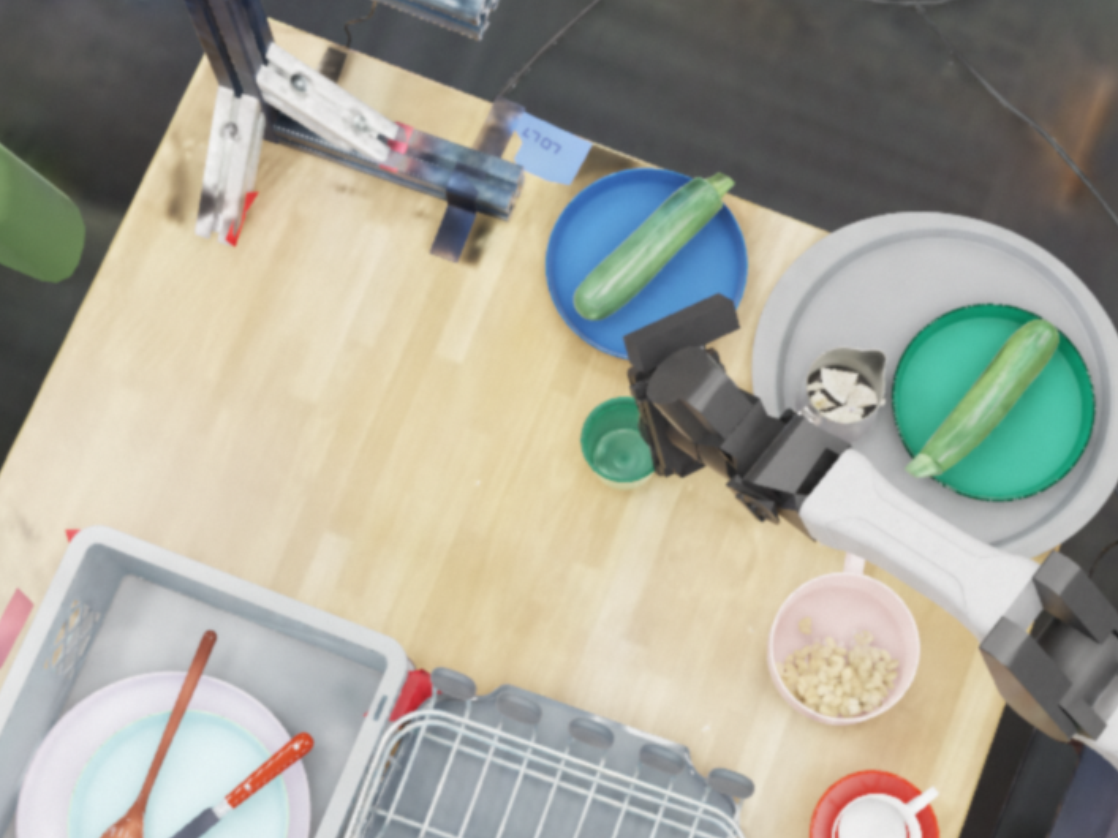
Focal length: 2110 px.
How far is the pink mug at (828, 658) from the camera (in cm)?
179.5
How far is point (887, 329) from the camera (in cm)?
193.9
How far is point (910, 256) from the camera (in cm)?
195.6
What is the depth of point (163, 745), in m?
1.788
